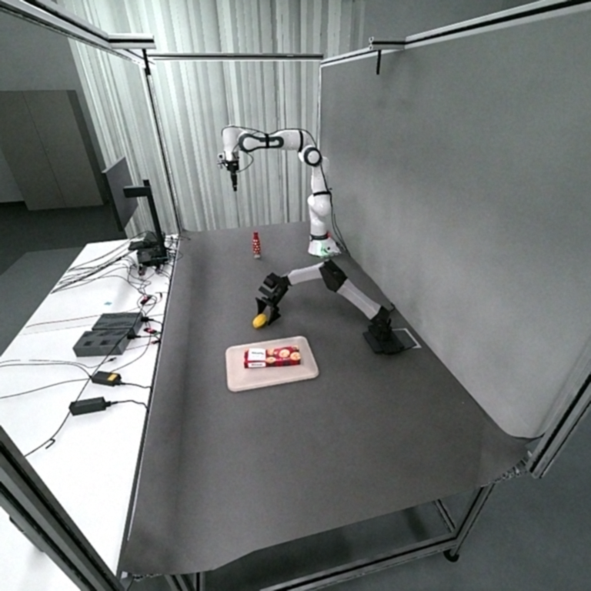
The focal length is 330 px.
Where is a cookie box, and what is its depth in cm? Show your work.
Location: (287, 352)
Edge pixels: (244, 359), (300, 355)
Span in pixels = √((300 − 244)² + (359 − 355)²) = 56 px
Actual span ≈ 23.3 cm
Depth = focal length × actual span ÷ span in pixels = 330 × 23.3 ÷ 56 = 137.3 cm
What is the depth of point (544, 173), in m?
0.853
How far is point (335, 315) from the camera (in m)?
1.726
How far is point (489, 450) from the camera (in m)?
1.073
